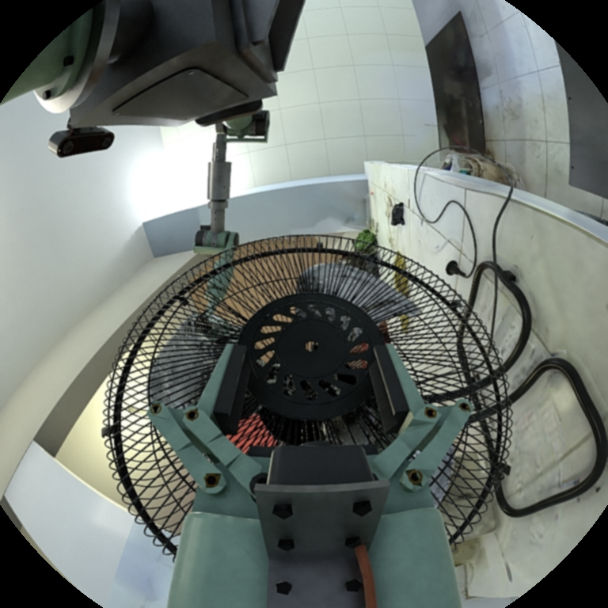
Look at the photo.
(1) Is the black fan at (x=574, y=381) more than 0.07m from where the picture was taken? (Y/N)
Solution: Y
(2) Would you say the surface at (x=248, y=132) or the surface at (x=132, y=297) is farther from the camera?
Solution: surface at (x=132, y=297)
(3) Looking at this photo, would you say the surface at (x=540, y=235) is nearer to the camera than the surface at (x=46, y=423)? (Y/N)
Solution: Y
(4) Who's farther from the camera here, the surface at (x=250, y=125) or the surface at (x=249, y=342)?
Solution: surface at (x=250, y=125)
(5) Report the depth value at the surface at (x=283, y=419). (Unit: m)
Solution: 0.151
